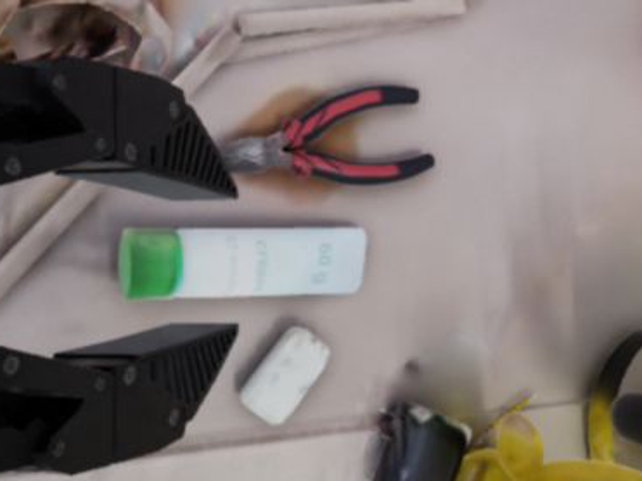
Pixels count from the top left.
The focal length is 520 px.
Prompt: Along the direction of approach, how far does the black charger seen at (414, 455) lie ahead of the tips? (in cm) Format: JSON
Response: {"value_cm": 9.7}

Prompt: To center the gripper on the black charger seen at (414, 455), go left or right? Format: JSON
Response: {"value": "right"}

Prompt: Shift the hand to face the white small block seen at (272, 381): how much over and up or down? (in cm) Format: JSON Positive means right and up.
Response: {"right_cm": 0.4, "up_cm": -6.3}

